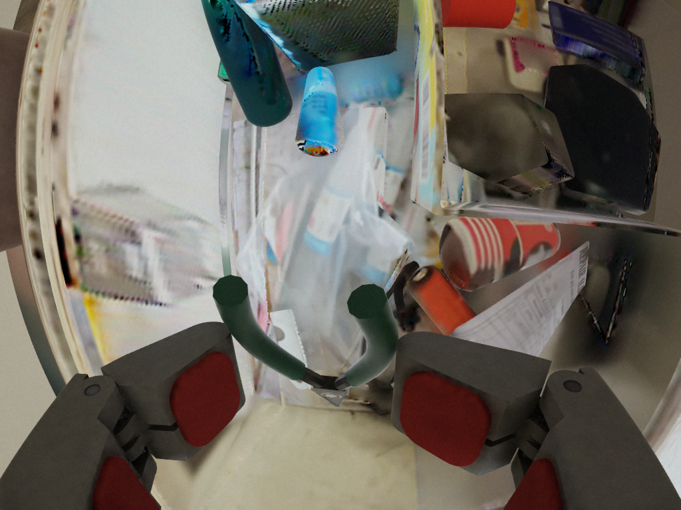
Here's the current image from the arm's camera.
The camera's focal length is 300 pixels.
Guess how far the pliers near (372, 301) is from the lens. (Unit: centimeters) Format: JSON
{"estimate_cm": 8.0}

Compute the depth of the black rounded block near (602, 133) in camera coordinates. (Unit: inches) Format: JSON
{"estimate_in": 4.9}

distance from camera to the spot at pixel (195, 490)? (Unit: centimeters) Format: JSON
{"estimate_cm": 14.4}

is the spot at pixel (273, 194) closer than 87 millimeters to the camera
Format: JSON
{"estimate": false}

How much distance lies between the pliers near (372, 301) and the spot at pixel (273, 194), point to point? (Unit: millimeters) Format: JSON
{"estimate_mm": 147}

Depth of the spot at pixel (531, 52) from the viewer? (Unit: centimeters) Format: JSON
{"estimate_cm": 13.6}

